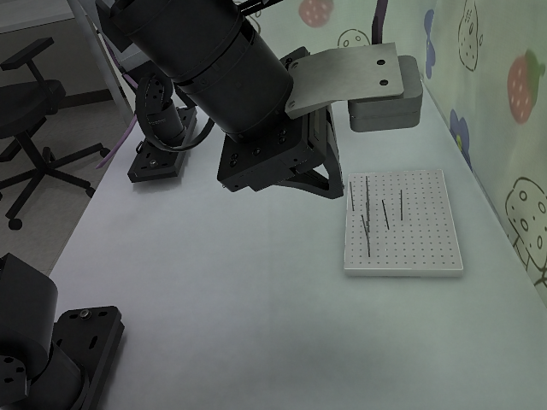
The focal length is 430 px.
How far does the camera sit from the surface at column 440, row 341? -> 414 mm.
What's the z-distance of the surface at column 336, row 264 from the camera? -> 512 mm.
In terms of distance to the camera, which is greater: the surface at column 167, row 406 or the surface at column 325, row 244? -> The surface at column 325, row 244.
